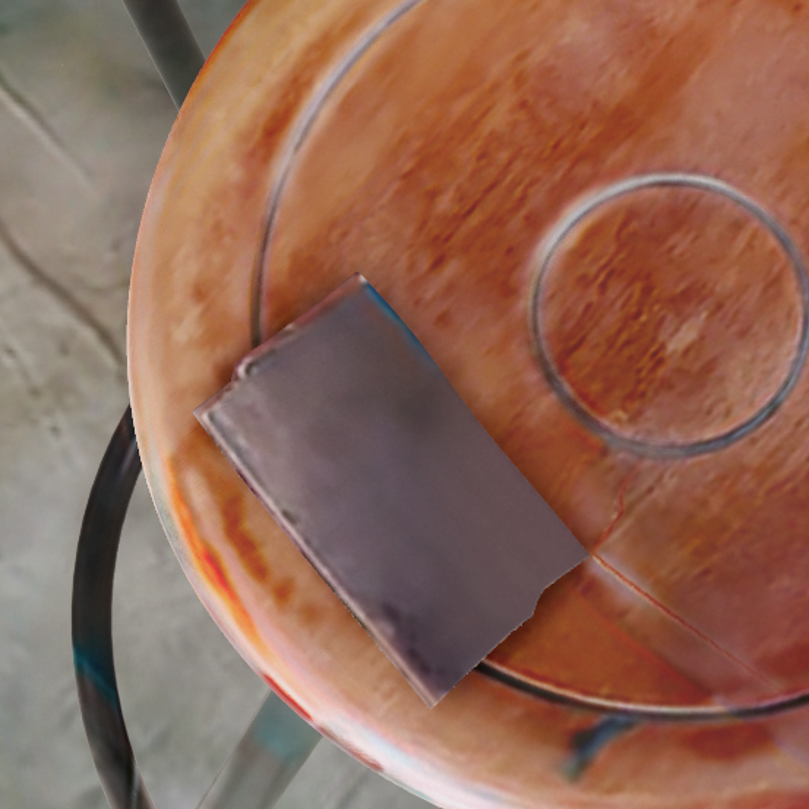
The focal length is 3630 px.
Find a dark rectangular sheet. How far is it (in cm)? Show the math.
Location: (376, 496)
Edge pixels: (271, 336), (510, 634)
Size in pixels = √((510 − 271)² + (634 − 336)²) = 382 px
Actual size ≈ 11.8 cm
Depth = focal length × actual size ÷ size in pixels = 3630 × 11.8 ÷ 382 = 112.1 cm
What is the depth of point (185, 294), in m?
1.122
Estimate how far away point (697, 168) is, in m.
1.123
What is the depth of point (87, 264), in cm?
191.7
